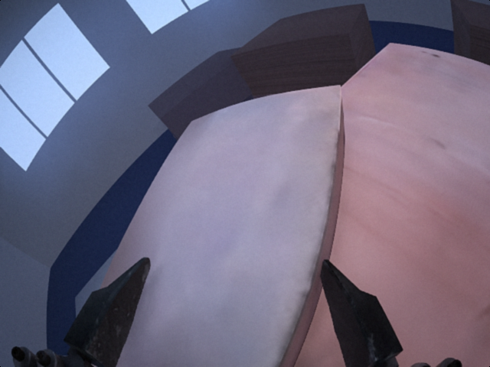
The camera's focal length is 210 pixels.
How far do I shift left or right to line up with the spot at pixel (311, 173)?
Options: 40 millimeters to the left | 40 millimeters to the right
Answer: 40 millimeters to the right
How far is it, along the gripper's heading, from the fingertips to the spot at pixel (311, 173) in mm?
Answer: 16 millimeters
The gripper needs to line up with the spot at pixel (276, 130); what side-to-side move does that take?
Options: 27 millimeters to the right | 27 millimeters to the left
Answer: 27 millimeters to the right
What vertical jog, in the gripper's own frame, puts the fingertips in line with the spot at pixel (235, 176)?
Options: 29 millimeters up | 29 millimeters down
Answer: 29 millimeters up
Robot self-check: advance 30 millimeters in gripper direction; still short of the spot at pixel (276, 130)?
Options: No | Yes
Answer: Yes
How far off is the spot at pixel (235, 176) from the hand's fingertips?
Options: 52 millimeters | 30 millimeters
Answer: 52 millimeters
